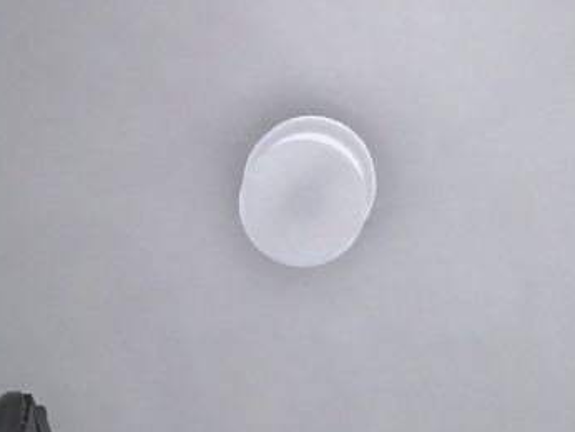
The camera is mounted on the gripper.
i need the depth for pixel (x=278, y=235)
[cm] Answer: 11 cm.
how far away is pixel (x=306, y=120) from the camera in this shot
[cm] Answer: 14 cm.
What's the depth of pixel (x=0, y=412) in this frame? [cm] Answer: 10 cm.
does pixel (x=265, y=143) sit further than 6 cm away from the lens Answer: Yes.
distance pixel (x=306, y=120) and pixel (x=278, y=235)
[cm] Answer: 3 cm.
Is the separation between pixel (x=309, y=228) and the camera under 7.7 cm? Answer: No.
